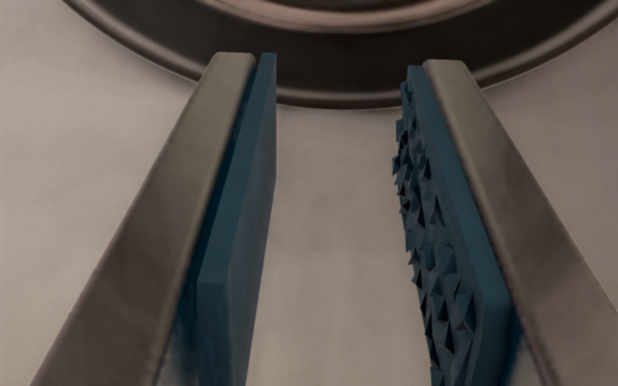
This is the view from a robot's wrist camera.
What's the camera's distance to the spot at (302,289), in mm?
142
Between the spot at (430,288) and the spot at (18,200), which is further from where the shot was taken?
spot at (18,200)
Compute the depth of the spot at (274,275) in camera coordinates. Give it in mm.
143
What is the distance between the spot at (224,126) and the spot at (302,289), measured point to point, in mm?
78
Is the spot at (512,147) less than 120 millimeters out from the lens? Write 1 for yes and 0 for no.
1
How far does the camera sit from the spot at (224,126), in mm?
70
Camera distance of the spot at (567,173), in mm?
156
